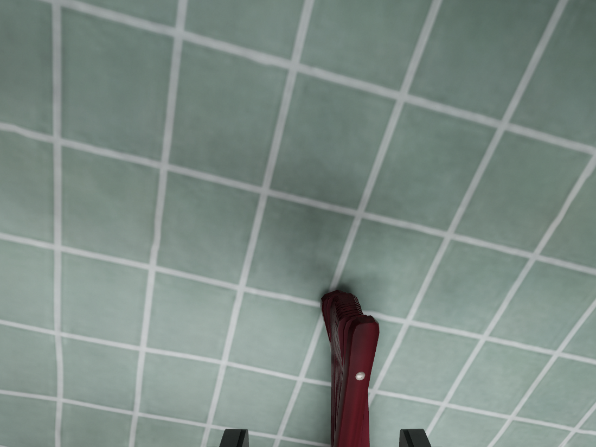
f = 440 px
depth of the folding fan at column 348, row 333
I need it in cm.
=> The depth is 17.1 centimeters.
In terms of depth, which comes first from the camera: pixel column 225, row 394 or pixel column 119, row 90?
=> Pixel column 119, row 90 is nearer.
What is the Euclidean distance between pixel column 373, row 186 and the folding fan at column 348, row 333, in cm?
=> roughly 5.8 centimeters
